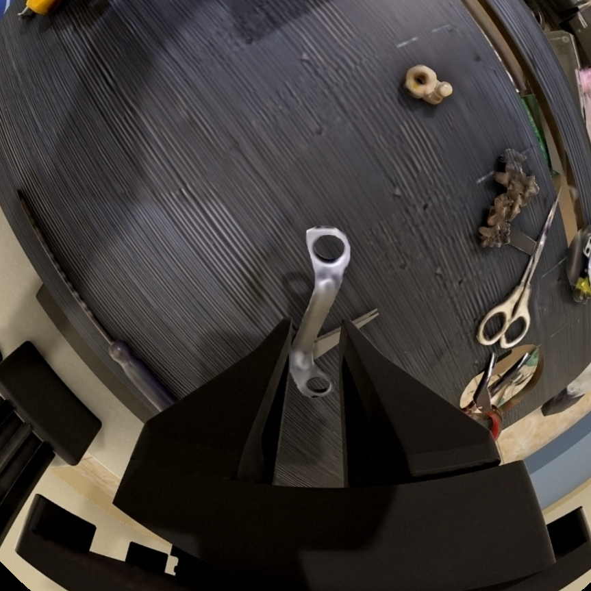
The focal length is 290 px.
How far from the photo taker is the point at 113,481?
2.900 ft

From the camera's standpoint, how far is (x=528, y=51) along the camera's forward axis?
0.264 feet

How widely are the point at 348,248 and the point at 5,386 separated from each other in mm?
402

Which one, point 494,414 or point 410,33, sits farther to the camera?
point 494,414

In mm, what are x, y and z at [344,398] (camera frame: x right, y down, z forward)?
(17, 36, 97)

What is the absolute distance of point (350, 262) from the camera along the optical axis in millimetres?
145

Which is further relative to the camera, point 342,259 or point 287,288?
point 287,288

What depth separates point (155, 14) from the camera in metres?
0.09

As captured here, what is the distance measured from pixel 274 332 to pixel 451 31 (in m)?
0.17

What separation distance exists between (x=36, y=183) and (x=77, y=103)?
0.216ft

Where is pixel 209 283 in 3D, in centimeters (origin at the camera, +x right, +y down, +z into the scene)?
(-4.8, -0.6, 15.6)

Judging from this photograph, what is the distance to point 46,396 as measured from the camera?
0.26 m

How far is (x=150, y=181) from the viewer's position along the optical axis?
132 mm

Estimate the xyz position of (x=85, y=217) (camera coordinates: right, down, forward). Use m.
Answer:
(-0.132, -0.046, 0.143)

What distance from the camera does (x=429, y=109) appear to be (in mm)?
108

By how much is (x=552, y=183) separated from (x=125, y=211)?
0.25 metres

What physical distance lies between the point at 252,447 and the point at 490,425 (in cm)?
25.4

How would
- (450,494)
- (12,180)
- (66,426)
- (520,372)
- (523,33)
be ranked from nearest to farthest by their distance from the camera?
(450,494)
(523,33)
(12,180)
(66,426)
(520,372)

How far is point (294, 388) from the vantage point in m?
0.18

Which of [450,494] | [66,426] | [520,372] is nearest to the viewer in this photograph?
[450,494]

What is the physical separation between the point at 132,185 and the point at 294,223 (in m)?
0.09

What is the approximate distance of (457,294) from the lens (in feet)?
0.49
